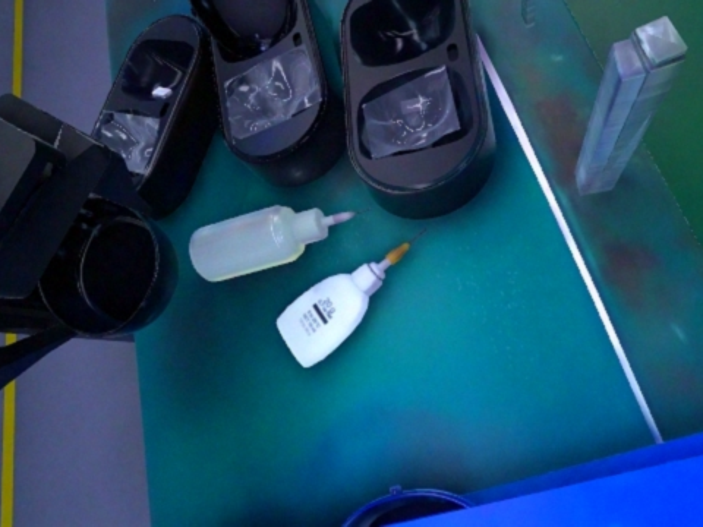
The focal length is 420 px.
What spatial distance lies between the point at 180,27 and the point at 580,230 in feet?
1.15

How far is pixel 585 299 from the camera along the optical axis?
0.775 ft

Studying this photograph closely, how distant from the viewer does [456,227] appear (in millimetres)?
274

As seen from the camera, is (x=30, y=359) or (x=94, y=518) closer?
(x=30, y=359)

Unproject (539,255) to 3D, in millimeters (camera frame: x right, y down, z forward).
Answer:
(114, -5, 251)

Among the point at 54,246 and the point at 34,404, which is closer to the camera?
the point at 54,246

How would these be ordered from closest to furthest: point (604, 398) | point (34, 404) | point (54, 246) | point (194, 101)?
point (54, 246) < point (604, 398) < point (194, 101) < point (34, 404)

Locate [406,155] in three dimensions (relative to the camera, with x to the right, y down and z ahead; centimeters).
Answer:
(3.4, -6.5, 25.3)

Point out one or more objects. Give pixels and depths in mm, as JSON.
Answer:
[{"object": "short post", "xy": [630, 95], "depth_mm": 159}, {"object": "large translucent squeeze bottle", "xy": [265, 227], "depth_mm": 279}, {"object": "square-capped stick", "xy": [653, 35], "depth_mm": 144}, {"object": "black holder", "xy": [271, 131], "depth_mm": 296}, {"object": "small white glue bottle", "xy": [322, 331], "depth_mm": 274}]

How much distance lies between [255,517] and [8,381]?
0.551 feet

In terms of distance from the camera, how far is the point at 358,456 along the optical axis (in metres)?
0.26

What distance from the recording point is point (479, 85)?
247 mm

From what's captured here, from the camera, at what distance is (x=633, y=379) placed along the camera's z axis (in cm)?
21.9

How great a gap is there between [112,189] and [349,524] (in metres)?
0.21

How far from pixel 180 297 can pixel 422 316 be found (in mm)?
197

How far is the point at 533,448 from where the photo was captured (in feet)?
0.75

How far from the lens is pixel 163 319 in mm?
345

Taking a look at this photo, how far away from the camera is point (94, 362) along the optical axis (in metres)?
1.38
